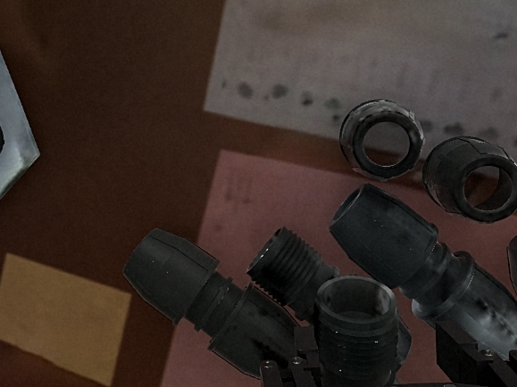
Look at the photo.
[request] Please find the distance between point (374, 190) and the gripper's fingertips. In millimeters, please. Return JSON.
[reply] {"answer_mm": 91}
